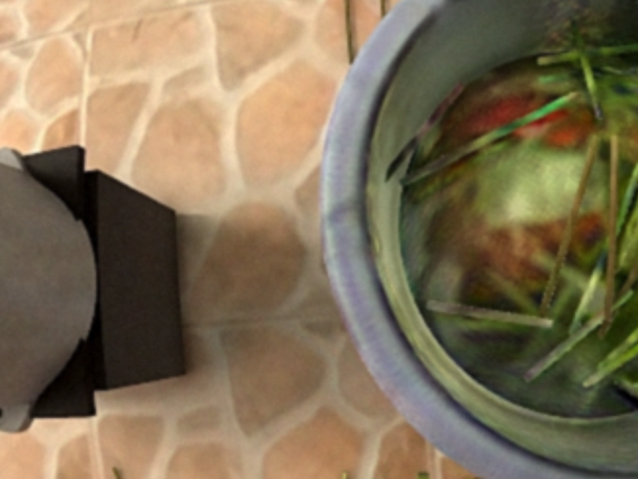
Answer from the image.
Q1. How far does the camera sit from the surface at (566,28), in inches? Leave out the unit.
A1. 11

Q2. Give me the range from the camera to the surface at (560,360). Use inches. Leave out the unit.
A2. 11

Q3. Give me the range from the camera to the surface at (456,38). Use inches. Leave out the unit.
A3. 10

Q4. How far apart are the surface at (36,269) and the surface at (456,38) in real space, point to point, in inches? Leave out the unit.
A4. 10

